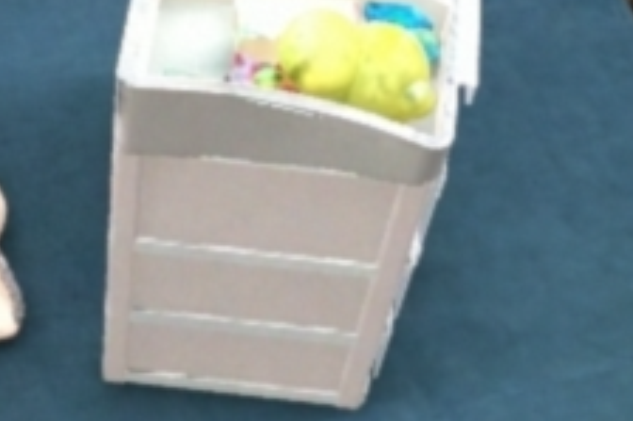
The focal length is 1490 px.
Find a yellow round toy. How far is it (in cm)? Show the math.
Position in the image: (394, 77)
Opposite edges: (280, 38), (429, 83)
Size in the image = √((429 − 280)² + (83 − 38)²) = 156 px
Actual size ≈ 6.4 cm
Depth = focal length × actual size / size in the image = 1490 × 6.4 / 156 = 61.1 cm
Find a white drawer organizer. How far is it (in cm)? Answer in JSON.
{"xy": [286, 286], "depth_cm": 69.8}
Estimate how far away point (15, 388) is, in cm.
76.7
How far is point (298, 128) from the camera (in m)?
0.604
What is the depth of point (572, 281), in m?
0.846
